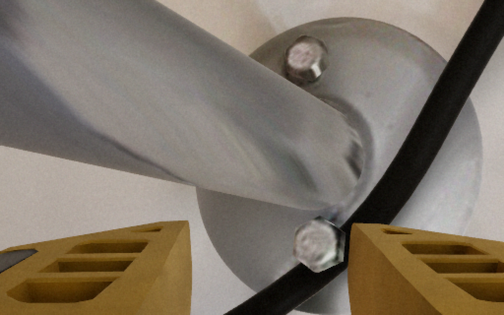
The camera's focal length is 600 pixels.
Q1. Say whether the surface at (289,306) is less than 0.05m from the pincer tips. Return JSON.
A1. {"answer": true}

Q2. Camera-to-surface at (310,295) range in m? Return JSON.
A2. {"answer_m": 0.135}

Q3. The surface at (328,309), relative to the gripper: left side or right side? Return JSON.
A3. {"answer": "right"}

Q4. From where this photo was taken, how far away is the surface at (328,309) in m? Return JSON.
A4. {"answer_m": 0.142}

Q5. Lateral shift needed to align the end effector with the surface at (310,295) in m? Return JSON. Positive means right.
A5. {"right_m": 0.010}

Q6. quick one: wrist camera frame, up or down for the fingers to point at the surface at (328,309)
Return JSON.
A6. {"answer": "down"}

